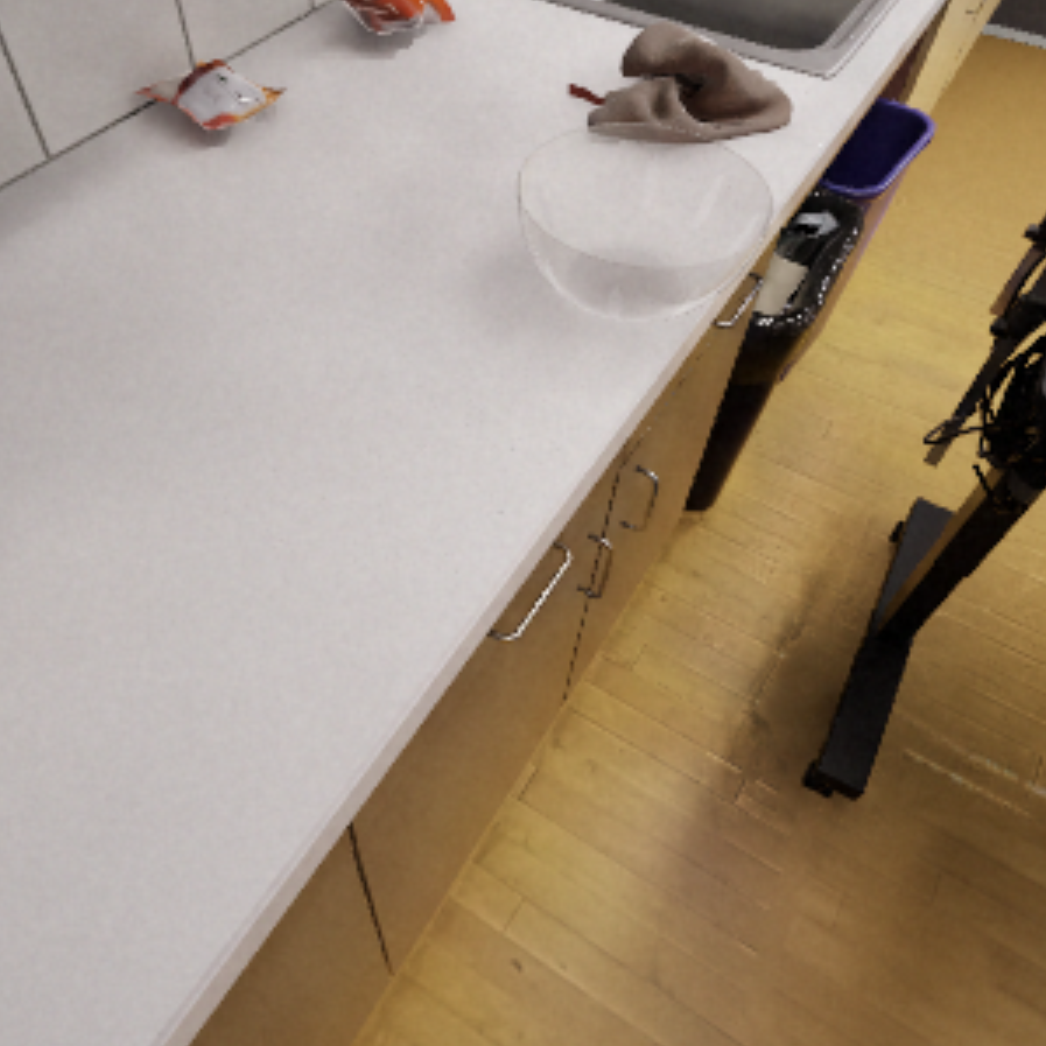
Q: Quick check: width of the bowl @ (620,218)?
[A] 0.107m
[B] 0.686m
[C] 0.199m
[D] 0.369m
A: C
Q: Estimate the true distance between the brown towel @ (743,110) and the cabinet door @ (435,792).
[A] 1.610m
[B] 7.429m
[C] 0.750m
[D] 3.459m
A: C
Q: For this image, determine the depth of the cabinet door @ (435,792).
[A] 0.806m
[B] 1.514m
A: A
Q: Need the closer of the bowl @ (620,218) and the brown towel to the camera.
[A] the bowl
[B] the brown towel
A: A
